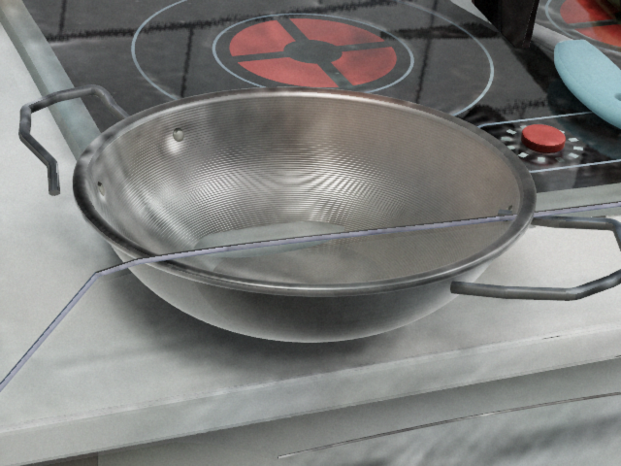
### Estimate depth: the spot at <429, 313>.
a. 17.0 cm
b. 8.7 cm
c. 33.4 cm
c

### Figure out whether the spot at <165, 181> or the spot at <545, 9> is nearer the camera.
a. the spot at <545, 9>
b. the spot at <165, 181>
b

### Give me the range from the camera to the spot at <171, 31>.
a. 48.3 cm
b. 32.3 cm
a

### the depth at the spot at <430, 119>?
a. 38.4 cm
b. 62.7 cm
a

